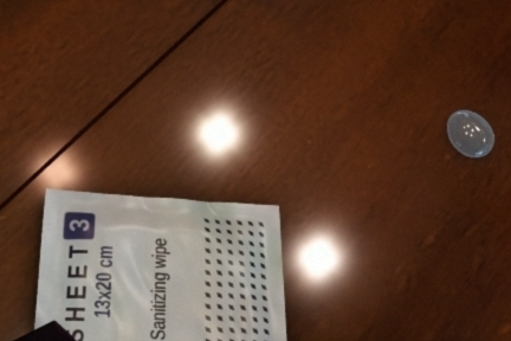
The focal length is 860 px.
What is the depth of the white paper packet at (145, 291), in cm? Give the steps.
Actual span ≈ 7.8 cm
Edge pixels: (37, 289), (283, 295)
Span in the image = √((283 - 37)² + (295 - 289)²) = 246 px
Depth = focal length × actual span / span in the image = 860 × 7.8 / 246 = 27.3 cm
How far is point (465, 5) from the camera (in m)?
0.37
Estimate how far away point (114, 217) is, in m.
0.28
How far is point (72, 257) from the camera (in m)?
0.27
